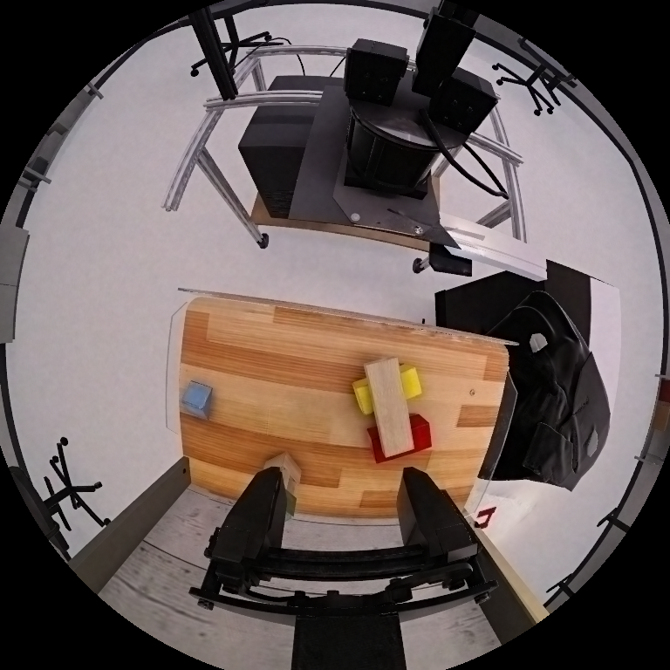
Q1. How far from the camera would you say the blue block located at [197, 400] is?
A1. 8.7 in, roughly.

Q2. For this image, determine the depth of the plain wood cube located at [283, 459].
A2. About 8.9 in from the camera.

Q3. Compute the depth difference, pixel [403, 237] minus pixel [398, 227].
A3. 15.4 in behind.

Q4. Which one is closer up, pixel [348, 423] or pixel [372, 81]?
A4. Pixel [372, 81] is nearer the lens.

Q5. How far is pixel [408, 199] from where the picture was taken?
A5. 8.8 in, roughly.

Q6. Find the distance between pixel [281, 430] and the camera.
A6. Looks like 9.5 in.

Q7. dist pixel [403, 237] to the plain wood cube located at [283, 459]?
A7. 23.8 in or so.

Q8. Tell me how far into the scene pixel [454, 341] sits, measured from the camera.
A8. Looks like 9.8 in.

